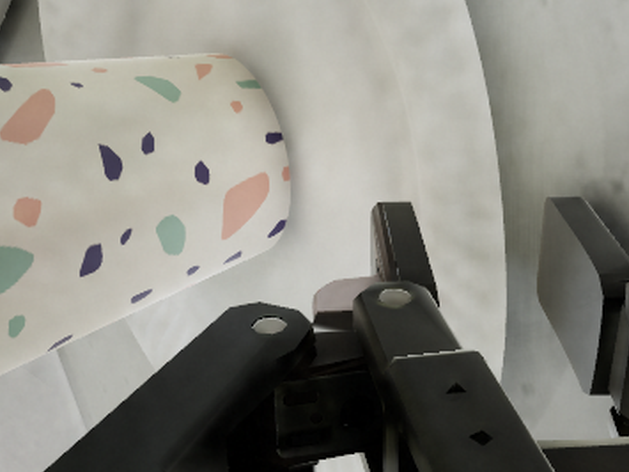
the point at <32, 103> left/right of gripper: left
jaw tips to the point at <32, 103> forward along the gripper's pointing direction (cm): 4.9
